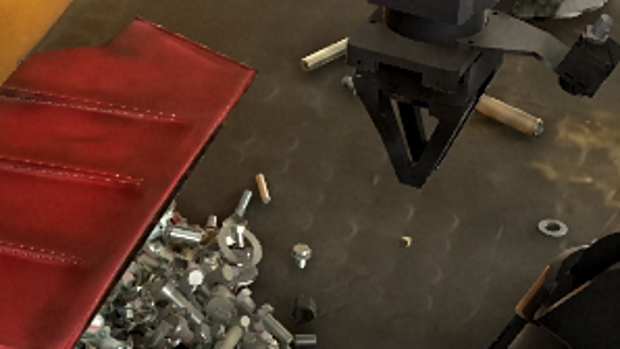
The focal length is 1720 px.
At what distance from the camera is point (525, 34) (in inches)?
36.49

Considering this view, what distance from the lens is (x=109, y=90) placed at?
905mm

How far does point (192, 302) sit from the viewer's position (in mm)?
929

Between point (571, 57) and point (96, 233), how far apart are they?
0.900ft

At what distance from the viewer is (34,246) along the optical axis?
785mm

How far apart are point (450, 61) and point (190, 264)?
0.190 m

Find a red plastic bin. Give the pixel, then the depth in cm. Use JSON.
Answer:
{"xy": [1, 212], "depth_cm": 80.7}

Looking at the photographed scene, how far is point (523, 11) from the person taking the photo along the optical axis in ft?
4.157

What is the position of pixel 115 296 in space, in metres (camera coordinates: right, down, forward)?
(-0.099, 0.062, 0.886)

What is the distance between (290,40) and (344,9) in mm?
67

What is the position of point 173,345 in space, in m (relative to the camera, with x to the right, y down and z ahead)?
(-0.071, 0.090, 0.911)

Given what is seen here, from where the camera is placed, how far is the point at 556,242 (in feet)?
3.396

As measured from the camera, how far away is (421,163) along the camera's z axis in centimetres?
96.9

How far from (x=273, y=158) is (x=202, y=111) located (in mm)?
219

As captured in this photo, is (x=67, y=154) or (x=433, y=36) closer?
(x=67, y=154)

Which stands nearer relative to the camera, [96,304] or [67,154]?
[96,304]

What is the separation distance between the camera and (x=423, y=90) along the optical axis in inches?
36.48
